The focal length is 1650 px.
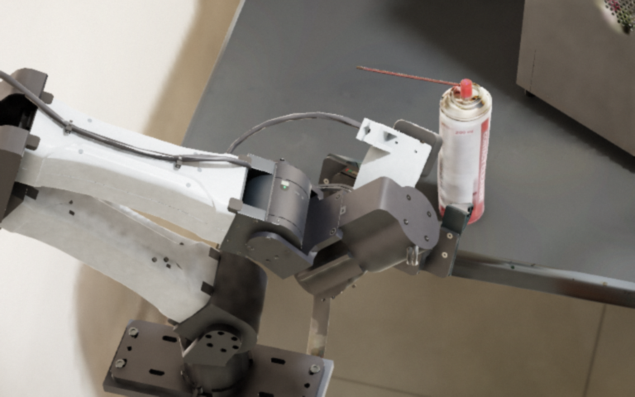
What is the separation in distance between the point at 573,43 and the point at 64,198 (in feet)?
1.921

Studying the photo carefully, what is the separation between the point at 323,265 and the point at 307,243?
2.4cm

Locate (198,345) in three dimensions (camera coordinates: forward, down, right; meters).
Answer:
(1.490, 0.133, -0.107)

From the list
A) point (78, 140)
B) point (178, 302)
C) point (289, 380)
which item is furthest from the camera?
point (289, 380)

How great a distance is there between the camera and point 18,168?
131.9 centimetres

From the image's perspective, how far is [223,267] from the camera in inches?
58.25

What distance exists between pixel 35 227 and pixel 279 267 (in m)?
0.212

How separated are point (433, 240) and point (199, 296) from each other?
0.726 ft

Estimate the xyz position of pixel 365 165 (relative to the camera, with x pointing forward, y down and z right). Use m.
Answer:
(1.470, -0.030, 0.043)

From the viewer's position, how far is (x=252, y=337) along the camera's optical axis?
1484 mm

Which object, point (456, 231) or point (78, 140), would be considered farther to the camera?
point (456, 231)

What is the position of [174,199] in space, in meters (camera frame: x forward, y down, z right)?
(1.356, 0.001, -0.118)

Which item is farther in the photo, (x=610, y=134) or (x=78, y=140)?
(x=610, y=134)

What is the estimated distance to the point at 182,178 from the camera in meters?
1.351

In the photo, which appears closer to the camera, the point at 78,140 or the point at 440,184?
the point at 78,140

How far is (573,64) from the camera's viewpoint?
1.716m

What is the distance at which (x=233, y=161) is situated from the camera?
4.476ft

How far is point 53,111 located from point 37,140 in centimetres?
3.0

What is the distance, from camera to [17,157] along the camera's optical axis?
1.309 m

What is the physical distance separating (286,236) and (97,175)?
0.162 m

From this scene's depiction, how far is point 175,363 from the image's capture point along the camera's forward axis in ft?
5.225

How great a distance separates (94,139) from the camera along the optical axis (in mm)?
1337

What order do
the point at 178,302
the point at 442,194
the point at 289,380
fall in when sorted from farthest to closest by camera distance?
the point at 442,194 > the point at 289,380 > the point at 178,302
